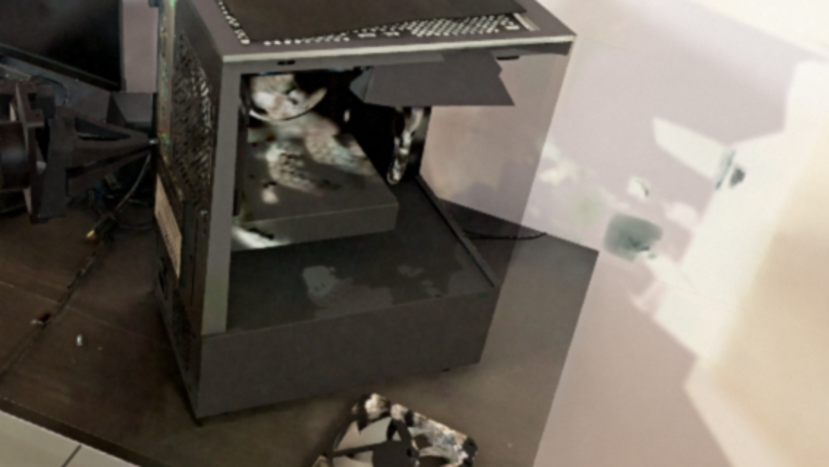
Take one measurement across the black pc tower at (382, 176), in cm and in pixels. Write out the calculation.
Real size: about 35.4 cm
Opposite edges: (152, 179), (535, 175)
Apparent size = sqrt((535 - 152)^2 + (179 - 175)^2) = 383 px
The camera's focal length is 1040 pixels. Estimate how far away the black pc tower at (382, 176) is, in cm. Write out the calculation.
Distance = focal length * real size / apparent size = 1040 * 35.4 / 383 = 96.1 cm
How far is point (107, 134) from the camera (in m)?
0.888
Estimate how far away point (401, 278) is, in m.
0.999
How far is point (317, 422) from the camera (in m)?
0.986
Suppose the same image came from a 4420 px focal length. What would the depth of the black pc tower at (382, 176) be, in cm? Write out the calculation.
Distance = focal length * real size / apparent size = 4420 * 35.4 / 383 = 408.5 cm
